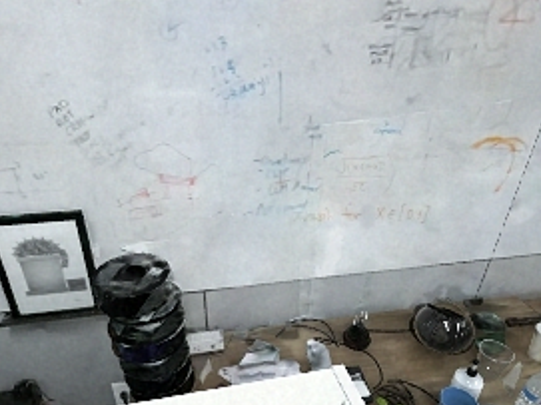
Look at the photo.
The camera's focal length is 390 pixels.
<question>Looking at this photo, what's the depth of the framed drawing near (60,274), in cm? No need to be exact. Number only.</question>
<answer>110</answer>
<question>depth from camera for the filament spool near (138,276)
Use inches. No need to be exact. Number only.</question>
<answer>40</answer>
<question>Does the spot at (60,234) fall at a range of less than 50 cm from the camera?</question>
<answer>nope</answer>
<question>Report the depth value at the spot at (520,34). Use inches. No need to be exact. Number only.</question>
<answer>46</answer>
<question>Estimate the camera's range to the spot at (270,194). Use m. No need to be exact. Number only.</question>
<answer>1.19</answer>
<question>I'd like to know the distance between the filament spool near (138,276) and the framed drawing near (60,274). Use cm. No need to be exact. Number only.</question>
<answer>27</answer>
